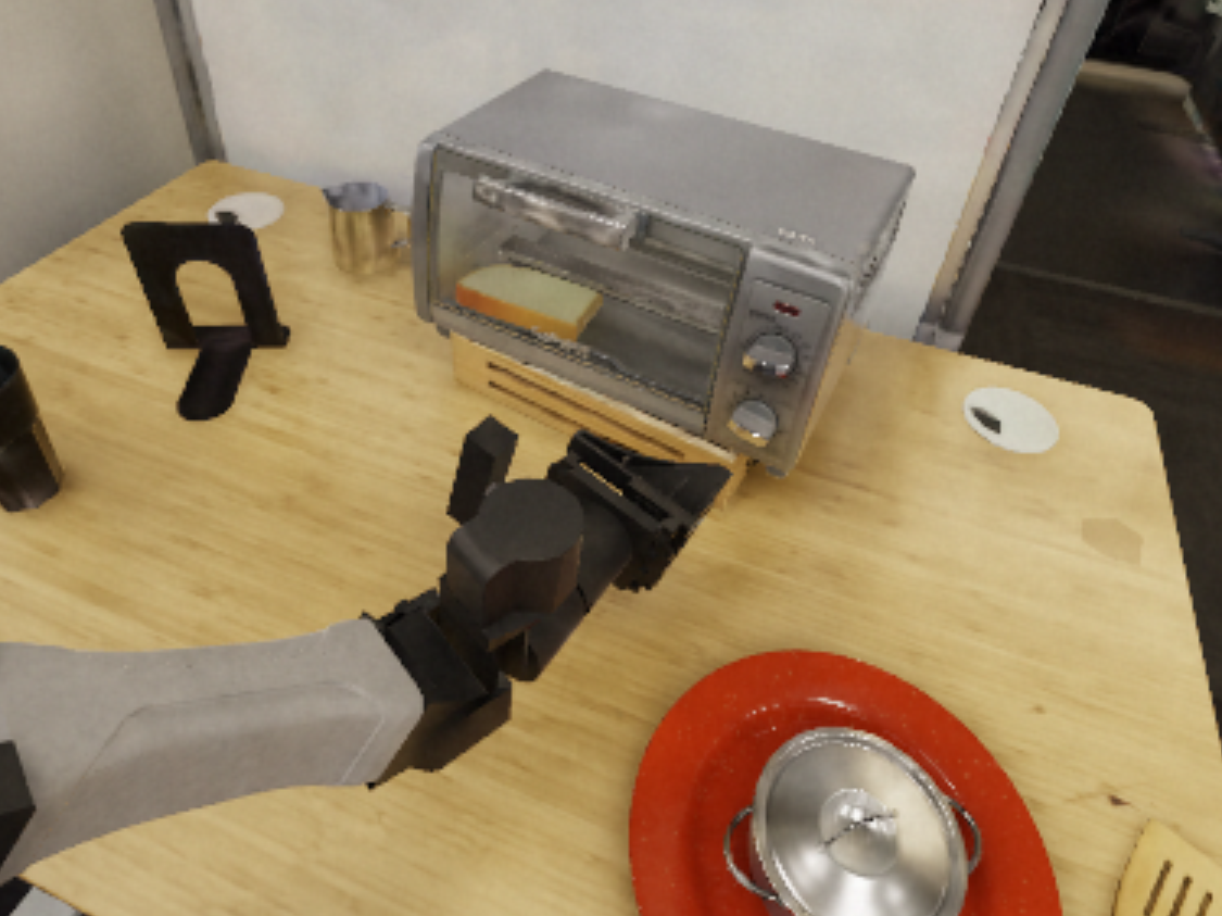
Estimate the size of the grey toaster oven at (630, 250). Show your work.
Real size ≈ 40.4 cm
Opposite edges: (414, 178), (866, 329)
Apparent size = √((866 − 414)² + (329 − 178)²) = 477 px
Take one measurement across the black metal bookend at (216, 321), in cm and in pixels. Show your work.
Real size ≈ 16.5 cm
Opposite edges: (186, 222), (237, 385)
Apparent size = √((237 − 186)² + (385 − 222)²) = 171 px
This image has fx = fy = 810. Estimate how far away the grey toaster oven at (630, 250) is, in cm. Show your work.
Distance from the camera = focal length × real size ÷ apparent size = 810 × 40.4 ÷ 477 = 68.6 cm
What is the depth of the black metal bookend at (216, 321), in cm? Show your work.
Distance from the camera = focal length × real size ÷ apparent size = 810 × 16.5 ÷ 171 = 78.2 cm
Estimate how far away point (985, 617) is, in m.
0.649
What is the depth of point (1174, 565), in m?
0.697
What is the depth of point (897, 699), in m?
0.571
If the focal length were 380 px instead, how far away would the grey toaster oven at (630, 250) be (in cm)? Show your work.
Distance from the camera = focal length × real size ÷ apparent size = 380 × 40.4 ÷ 477 = 32.2 cm
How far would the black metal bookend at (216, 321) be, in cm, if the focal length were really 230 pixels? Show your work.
Distance from the camera = focal length × real size ÷ apparent size = 230 × 16.5 ÷ 171 = 22.2 cm
